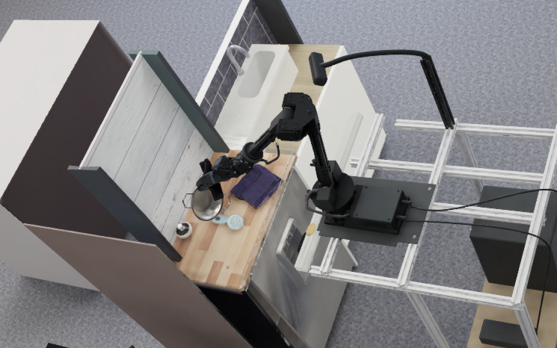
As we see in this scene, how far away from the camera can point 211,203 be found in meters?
2.22

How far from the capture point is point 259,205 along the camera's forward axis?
224.9 centimetres

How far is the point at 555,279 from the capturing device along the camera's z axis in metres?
2.31

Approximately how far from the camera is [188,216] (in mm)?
2328

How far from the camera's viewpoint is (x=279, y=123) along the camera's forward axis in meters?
1.82

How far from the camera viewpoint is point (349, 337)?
2.63 m

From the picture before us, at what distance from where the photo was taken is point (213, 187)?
2127 millimetres

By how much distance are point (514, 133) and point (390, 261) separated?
2.460 ft

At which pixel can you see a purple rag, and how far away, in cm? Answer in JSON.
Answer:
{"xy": [262, 191], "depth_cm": 227.0}

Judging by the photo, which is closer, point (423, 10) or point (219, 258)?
point (219, 258)

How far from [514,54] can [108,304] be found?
5.325ft

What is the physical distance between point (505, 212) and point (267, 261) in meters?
0.62

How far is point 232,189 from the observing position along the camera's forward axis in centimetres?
231.2

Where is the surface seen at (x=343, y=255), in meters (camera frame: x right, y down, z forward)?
(0.196, 0.246, 2.668)

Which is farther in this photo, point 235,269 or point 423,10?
point 423,10

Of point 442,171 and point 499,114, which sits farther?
point 499,114

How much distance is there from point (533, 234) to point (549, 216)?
0.36 metres

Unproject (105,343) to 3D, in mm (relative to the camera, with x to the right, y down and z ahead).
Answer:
(-580, 571, 2961)

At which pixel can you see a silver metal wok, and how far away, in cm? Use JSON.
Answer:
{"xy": [203, 210], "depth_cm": 221.2}
